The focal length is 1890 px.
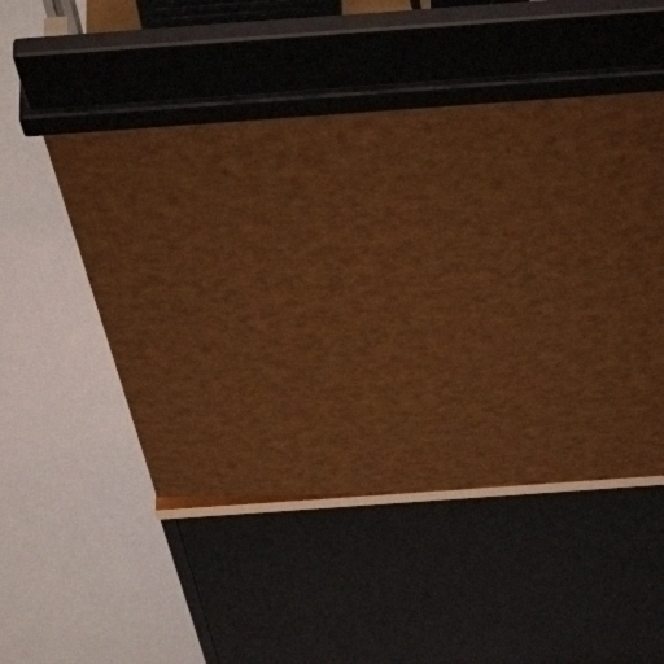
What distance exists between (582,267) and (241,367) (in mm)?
170

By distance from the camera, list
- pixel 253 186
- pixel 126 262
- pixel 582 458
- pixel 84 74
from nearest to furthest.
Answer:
pixel 84 74
pixel 253 186
pixel 126 262
pixel 582 458

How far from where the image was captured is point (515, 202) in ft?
2.483

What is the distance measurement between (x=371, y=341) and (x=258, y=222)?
115 millimetres

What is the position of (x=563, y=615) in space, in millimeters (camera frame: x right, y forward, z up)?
(147, 1195, -179)

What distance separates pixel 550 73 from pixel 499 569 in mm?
495

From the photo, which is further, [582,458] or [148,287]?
[582,458]

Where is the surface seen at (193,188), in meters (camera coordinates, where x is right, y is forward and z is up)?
(-0.054, 0.740, 0.056)

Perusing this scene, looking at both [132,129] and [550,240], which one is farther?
[550,240]

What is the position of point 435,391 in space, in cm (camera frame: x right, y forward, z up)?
(4.9, 90.2, -2.8)

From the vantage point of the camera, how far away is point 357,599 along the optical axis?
1.149 meters

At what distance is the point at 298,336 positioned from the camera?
84.9 cm

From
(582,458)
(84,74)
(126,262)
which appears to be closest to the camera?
(84,74)

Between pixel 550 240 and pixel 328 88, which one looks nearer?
pixel 328 88

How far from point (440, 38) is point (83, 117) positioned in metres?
0.133

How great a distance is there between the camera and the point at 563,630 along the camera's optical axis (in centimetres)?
122.1

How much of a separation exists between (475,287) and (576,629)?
0.467 meters

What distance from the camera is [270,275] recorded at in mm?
800

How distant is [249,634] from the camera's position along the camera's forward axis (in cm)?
119.4

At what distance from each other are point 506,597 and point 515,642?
0.287 ft

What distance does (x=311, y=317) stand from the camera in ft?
2.733

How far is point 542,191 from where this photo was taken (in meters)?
0.750

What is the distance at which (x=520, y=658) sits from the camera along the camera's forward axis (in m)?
1.265
